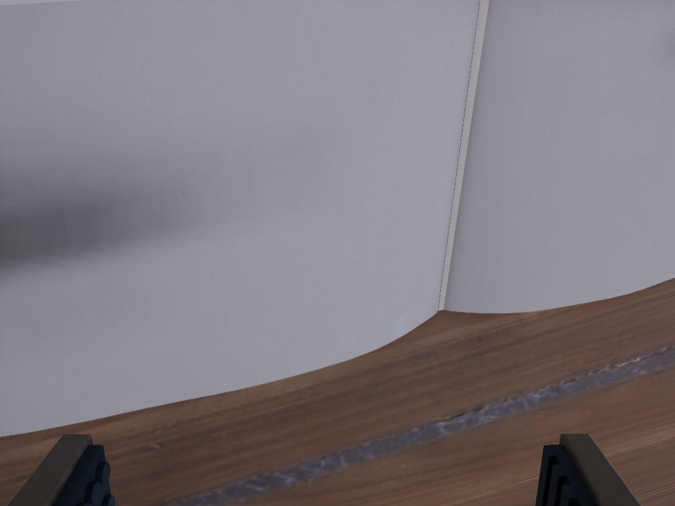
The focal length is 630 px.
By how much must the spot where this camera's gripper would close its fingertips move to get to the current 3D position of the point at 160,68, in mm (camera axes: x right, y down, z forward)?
(-56, -95, 105)

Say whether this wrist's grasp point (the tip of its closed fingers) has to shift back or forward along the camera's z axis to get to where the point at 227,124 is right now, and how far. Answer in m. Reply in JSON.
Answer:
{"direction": "forward", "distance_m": 0.122}

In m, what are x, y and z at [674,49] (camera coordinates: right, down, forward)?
(0.148, -0.089, 0.278)

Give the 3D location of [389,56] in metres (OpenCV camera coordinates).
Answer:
(0.020, -0.073, 0.237)

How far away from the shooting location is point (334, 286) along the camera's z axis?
0.924ft

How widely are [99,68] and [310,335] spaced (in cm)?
14.6

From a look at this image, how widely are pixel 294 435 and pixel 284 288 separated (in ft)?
0.444

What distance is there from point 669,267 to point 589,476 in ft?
1.038

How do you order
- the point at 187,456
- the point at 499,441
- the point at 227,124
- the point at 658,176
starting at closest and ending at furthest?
1. the point at 227,124
2. the point at 658,176
3. the point at 187,456
4. the point at 499,441

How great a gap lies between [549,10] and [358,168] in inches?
3.89

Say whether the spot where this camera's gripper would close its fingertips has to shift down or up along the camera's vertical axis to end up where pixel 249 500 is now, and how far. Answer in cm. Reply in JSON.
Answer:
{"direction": "down", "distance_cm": 12.0}

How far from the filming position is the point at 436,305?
1.104ft

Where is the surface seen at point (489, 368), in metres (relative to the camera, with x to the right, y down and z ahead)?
(0.092, 0.070, 0.384)

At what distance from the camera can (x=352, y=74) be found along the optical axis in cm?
23.4

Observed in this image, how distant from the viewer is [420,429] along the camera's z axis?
0.400 meters

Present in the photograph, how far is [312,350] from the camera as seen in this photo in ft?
0.977

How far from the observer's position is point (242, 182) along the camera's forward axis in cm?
23.9

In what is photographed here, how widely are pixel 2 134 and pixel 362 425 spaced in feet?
0.849

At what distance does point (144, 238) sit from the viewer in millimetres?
239

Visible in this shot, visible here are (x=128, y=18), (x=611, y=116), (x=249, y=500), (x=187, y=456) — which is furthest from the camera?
(x=249, y=500)

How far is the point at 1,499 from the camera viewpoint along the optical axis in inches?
13.30

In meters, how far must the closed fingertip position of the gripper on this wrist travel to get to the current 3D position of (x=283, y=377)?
0.200

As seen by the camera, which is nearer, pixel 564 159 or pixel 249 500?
pixel 564 159

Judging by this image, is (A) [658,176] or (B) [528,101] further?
(A) [658,176]

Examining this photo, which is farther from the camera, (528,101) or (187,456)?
(187,456)

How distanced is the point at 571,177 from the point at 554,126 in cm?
3.0

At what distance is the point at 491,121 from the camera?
0.914ft
